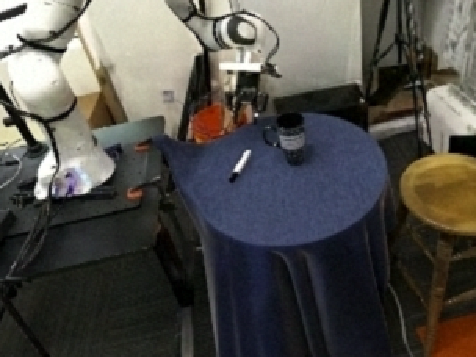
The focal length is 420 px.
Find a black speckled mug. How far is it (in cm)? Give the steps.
Position in the image: (290, 146)
Edges: (284, 112), (284, 161)
Size in pixels = 161 - 112 = 49 px
Real size ~ 15.1 cm
Depth = focal length * real size / size in pixels = 420 * 15.1 / 49 = 129.4 cm
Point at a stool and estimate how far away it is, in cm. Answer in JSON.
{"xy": [475, 201], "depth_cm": 129.0}
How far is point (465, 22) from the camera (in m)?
2.266
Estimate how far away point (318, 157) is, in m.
1.336
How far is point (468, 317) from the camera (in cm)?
159.6
